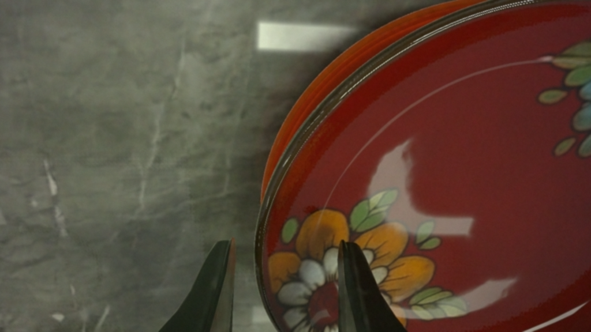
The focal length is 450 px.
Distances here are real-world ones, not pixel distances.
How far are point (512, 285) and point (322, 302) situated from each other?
7.7 cm

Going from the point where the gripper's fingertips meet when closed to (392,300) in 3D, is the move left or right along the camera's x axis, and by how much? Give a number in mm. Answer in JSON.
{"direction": "right", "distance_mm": 41}

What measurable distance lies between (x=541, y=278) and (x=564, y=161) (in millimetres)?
53

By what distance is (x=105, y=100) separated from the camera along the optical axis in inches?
6.38

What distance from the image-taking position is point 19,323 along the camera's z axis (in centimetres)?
20.5

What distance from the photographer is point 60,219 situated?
7.18 inches

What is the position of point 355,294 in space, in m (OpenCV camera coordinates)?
(0.016, 0.034, 0.118)

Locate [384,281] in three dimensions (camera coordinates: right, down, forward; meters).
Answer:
(0.034, 0.044, 0.170)

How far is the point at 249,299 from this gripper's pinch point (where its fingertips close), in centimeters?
7.4

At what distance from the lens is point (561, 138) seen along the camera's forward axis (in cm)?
14.7

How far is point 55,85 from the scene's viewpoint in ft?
0.517

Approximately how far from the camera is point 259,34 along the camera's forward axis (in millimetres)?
158

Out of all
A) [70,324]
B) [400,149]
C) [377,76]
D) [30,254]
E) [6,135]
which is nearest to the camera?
[377,76]

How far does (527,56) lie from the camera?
0.127 metres

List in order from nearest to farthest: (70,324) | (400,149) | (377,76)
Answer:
(377,76) < (400,149) < (70,324)

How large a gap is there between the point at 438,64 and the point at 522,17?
2.3 cm

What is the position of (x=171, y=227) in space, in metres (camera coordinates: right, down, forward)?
(-0.053, 0.026, 0.191)

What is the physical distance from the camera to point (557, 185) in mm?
157

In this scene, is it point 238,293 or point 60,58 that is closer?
point 60,58

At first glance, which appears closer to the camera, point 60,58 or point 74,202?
point 60,58

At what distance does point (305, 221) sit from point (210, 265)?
0.036m

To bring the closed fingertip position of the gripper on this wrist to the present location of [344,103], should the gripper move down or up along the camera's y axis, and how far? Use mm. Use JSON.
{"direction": "up", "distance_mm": 53}

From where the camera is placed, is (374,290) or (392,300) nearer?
(374,290)

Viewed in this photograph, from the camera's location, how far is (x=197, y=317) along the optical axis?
109 mm

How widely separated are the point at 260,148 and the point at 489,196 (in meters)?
0.086

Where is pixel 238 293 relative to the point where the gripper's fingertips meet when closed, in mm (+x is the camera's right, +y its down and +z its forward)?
(-24, 24, 63)
